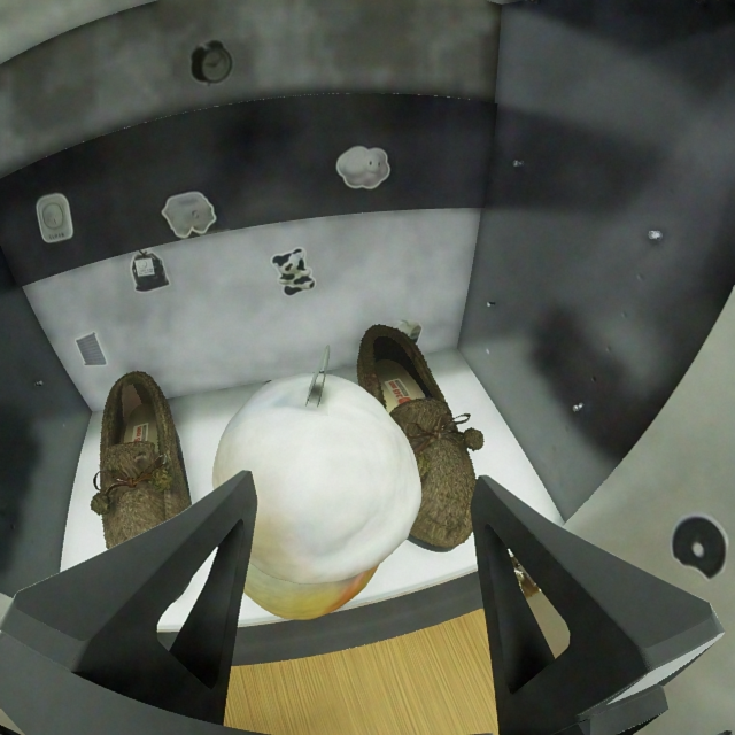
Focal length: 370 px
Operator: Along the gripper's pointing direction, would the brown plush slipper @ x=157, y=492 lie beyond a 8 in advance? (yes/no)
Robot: No.
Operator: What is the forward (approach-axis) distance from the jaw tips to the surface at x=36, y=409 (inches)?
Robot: Approx. 6.0 in.
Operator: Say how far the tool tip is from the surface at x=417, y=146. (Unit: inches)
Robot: Approx. 12.3 in.
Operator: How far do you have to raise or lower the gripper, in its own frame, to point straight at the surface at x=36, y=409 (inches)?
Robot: Down: 3.2 in.
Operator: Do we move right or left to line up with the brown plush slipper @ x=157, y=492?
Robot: Left.
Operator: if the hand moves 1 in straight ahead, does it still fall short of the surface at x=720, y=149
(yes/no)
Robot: Yes.
